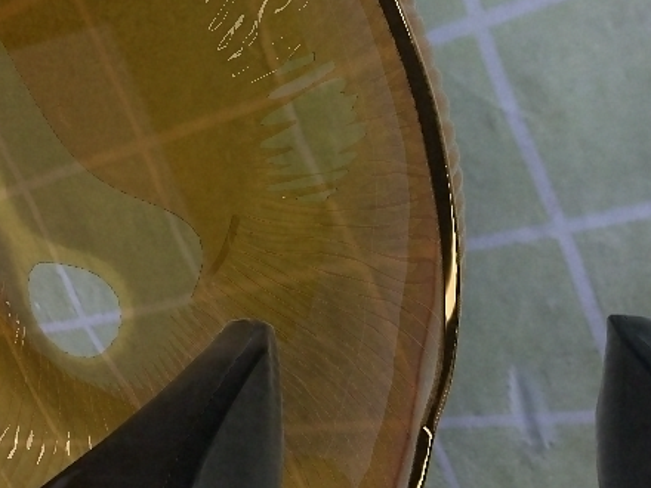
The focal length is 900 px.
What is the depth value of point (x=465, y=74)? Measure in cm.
15.3cm or so.
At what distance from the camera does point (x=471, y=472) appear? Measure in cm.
That's 19.8cm.
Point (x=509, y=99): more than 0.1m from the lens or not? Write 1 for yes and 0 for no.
1
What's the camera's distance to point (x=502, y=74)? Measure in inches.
It's about 5.9in away.
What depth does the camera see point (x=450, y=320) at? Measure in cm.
It's 13.0cm away.
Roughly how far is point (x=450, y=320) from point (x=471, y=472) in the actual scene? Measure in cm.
Straight line: 8.0cm.
